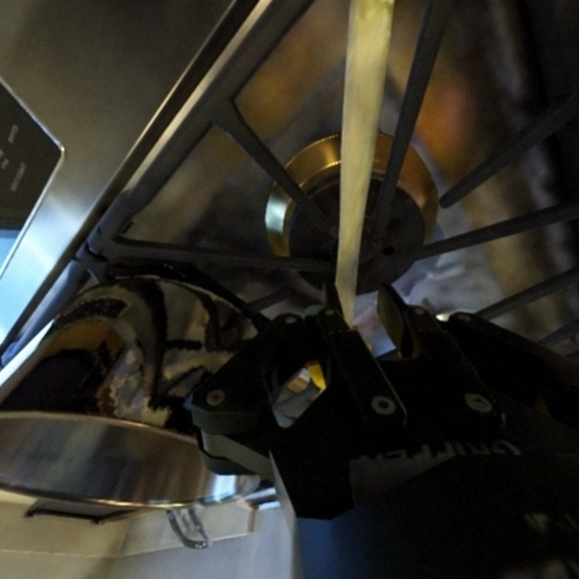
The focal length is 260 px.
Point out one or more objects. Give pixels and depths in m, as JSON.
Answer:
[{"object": "steel pot", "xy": [135, 354], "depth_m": 0.142}]

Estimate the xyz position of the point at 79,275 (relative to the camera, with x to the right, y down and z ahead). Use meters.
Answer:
(-0.148, -0.013, 0.200)

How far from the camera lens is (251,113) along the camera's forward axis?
0.535ft

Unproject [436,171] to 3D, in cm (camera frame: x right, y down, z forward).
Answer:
(12.6, -10.2, 20.2)

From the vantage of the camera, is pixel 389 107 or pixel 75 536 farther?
pixel 75 536

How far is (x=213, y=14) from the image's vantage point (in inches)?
4.38

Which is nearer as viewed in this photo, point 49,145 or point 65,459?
point 49,145

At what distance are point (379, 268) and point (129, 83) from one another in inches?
8.16

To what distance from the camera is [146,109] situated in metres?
0.139

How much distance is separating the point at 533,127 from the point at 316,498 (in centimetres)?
18.7

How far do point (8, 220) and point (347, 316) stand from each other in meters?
0.259

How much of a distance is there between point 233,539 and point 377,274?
0.824 metres

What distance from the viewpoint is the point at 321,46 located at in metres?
0.142

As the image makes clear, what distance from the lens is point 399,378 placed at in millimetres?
86

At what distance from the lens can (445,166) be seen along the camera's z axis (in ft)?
0.637

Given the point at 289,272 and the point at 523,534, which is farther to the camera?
the point at 289,272

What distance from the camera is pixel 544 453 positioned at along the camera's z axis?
60mm

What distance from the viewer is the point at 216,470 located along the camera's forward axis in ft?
0.283
